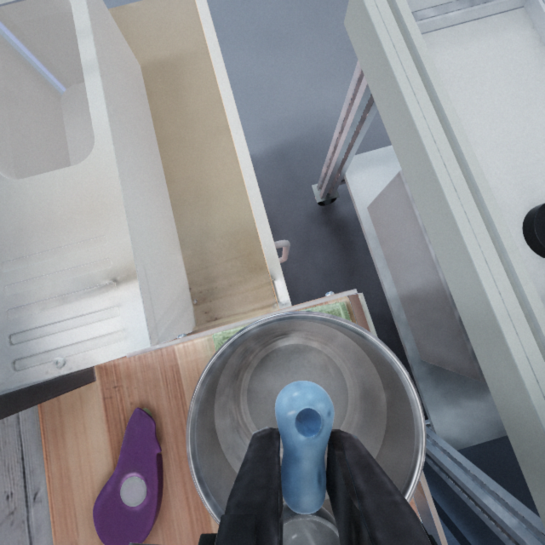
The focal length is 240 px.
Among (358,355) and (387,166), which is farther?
(387,166)

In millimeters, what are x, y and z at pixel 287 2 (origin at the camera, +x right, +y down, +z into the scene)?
(53, -958, 851)

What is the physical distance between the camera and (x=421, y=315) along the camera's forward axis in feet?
1.46

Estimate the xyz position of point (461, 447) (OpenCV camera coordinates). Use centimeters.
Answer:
(37.1, 34.2, 46.8)

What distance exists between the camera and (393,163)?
554 mm

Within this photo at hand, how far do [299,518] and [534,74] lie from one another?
1.463 feet

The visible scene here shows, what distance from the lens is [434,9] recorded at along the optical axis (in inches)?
10.14

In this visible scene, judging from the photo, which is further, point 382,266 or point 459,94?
point 382,266

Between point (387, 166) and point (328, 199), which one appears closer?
point (387, 166)

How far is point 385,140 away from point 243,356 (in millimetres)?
860

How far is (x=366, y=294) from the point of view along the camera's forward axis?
2.298 ft

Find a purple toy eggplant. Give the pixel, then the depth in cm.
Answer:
(124, 523), 15.8 cm

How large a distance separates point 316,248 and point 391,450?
0.62m

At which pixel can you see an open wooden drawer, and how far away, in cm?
(256, 195), 28.0 cm

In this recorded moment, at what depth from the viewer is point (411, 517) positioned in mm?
61

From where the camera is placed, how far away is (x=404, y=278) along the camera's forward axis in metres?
0.47

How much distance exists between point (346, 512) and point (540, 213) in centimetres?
30.6

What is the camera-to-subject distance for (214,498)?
4.74 inches

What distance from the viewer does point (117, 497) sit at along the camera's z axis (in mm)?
160
